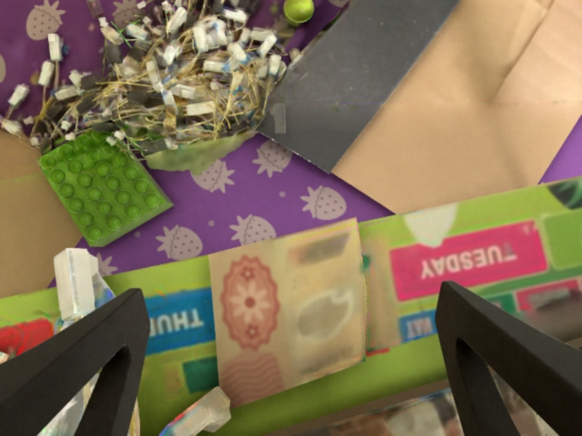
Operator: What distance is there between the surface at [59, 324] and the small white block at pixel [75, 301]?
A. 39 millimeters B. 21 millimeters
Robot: A
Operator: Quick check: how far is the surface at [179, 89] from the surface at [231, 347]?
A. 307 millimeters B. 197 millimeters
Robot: A
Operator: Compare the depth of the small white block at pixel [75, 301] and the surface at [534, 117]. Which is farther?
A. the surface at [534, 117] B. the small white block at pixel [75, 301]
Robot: A
